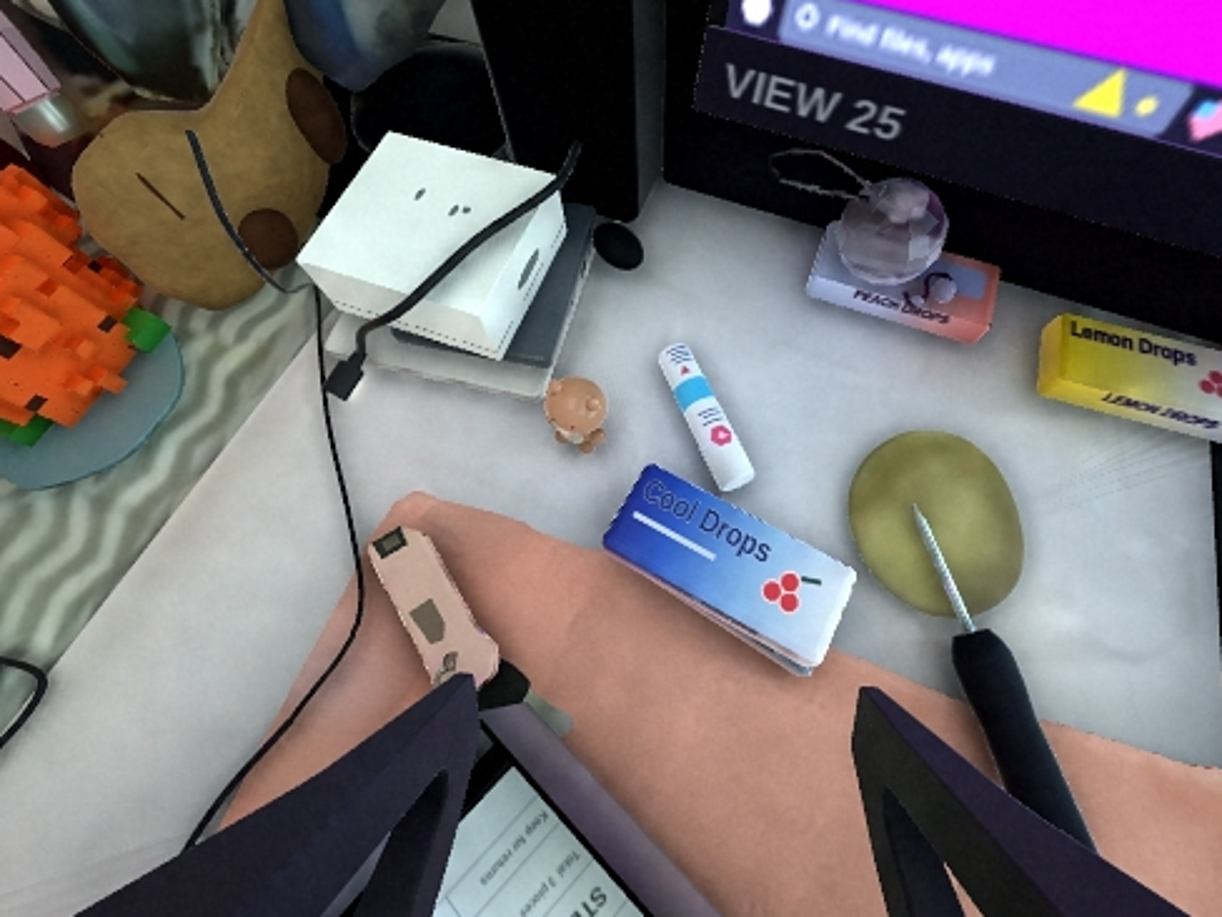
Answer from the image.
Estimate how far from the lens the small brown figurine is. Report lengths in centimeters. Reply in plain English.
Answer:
I'd estimate 23.1 cm.
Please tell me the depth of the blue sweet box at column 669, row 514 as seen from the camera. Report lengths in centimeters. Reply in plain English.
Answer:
Its depth is about 21.8 cm.
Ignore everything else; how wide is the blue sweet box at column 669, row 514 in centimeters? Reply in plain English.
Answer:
Somewhere near 3.8 cm.
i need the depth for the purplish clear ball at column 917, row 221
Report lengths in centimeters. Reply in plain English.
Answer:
24.2 cm from the camera.
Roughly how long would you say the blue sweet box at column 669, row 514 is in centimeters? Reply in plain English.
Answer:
close to 8.7 cm
